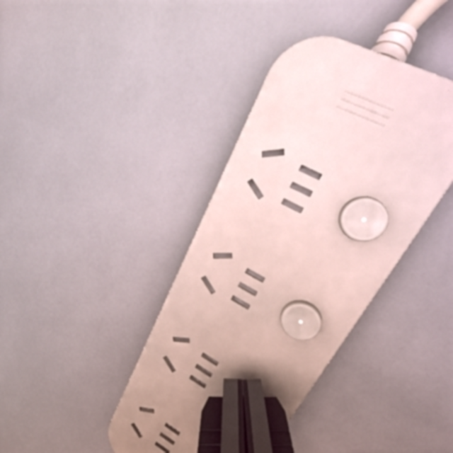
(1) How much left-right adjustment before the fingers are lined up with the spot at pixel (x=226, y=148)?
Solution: Looks like 0.2 inches to the left.
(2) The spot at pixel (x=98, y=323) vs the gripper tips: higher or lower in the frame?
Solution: The spot at pixel (x=98, y=323) is higher in the frame.
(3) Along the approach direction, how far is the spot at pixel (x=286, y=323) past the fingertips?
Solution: Roughly 0.6 inches.
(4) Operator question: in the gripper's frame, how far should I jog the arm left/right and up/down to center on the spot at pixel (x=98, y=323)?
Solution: The sideways and vertical offset from the gripper's axis to the spot at pixel (x=98, y=323) is 3.3 inches to the left and 0.8 inches down.
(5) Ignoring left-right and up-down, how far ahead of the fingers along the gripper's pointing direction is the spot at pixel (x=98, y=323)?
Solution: The spot at pixel (x=98, y=323): 2.6 inches.
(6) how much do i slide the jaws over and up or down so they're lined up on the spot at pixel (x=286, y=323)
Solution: Jog 0.6 inches to the right and 1.0 inches up.
